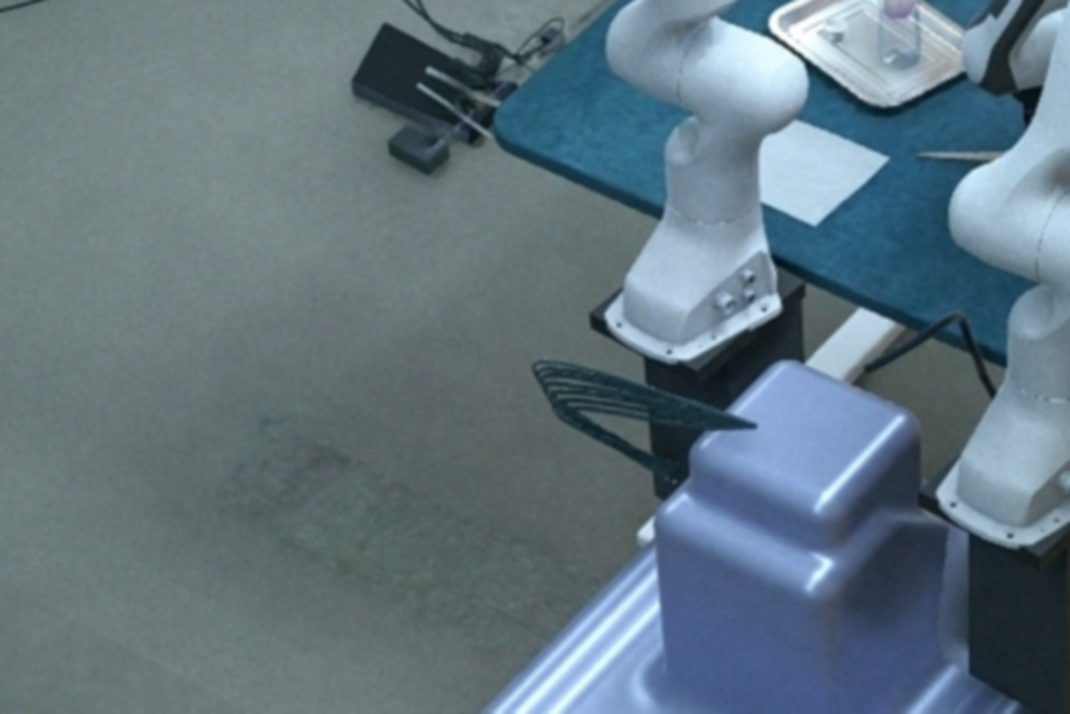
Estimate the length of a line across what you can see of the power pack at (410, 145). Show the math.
Actual size ≈ 9.2 cm
Edge pixels: (392, 136), (442, 161)
Size in pixels = sqrt((442 - 392)^2 + (161 - 136)^2) = 56 px
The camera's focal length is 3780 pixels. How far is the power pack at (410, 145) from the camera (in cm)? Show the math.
Distance = focal length * actual size / size in pixels = 3780 * 9.2 / 56 = 621.0 cm
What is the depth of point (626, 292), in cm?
451.6
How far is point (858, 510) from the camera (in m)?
4.313
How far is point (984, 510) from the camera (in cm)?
422.9
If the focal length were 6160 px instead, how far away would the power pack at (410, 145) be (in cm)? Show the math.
Distance = focal length * actual size / size in pixels = 6160 * 9.2 / 56 = 1012.0 cm
